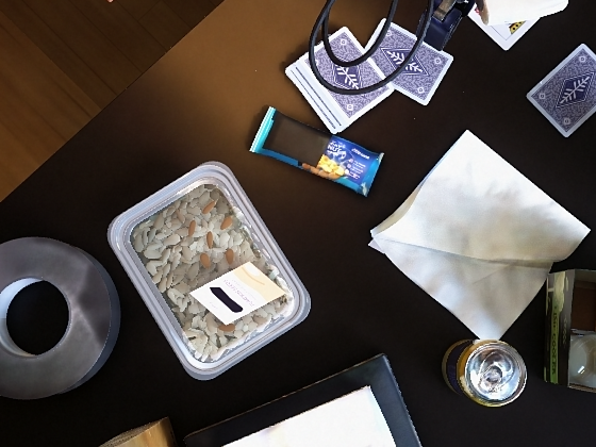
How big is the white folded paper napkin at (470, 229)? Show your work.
Physical size ≈ 16.5 cm
Edges: (418, 185), (540, 288)
Apparent size = sqrt((540 - 418)^2 + (288 - 185)^2) = 160 px
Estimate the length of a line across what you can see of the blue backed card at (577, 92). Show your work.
Physical size ≈ 6.3 cm
Edges: (554, 68), (594, 111)
Apparent size = sqrt((594 - 554)^2 + (111 - 68)^2) = 59 px
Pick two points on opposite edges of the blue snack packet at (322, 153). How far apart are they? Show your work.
Physical size ≈ 13.1 cm
Edges: (259, 128), (375, 175)
Apparent size = sqrt((375 - 259)^2 + (175 - 128)^2) = 125 px
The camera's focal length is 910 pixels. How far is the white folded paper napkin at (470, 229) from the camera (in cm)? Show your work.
Distance from the camera = focal length * physical size / apparent size = 910 * 16.5 / 160 = 93.8 cm
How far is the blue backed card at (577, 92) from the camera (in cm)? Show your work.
Distance from the camera = focal length * physical size / apparent size = 910 * 6.3 / 59 = 97.2 cm
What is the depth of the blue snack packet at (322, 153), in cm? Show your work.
Distance from the camera = focal length * physical size / apparent size = 910 * 13.1 / 125 = 95.4 cm
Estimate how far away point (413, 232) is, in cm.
93.5
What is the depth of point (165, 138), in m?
0.959
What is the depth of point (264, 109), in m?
0.966
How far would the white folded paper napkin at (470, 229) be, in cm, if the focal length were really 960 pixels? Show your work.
Distance from the camera = focal length * physical size / apparent size = 960 * 16.5 / 160 = 99.0 cm
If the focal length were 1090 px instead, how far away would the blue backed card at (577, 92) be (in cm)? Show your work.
Distance from the camera = focal length * physical size / apparent size = 1090 * 6.3 / 59 = 116.4 cm
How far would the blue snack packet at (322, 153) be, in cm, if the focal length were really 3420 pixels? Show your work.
Distance from the camera = focal length * physical size / apparent size = 3420 * 13.1 / 125 = 358.4 cm
